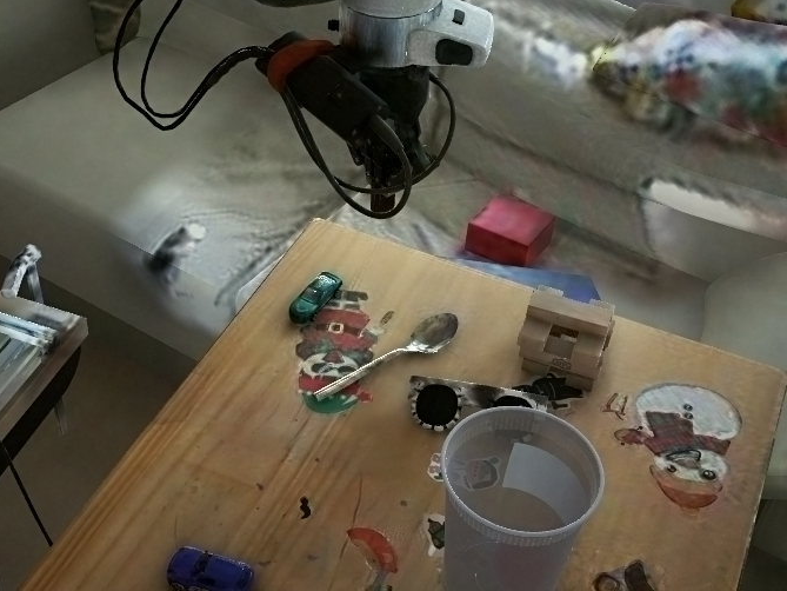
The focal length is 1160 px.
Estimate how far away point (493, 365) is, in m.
1.095
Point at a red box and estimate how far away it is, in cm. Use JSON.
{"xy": [507, 223], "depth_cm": 210.9}
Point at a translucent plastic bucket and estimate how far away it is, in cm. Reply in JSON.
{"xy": [531, 484], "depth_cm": 90.5}
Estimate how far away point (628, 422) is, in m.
1.047
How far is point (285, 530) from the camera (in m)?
0.945
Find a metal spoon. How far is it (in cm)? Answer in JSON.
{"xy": [431, 333], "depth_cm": 111.8}
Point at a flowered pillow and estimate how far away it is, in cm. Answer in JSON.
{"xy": [732, 57], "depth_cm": 199.7}
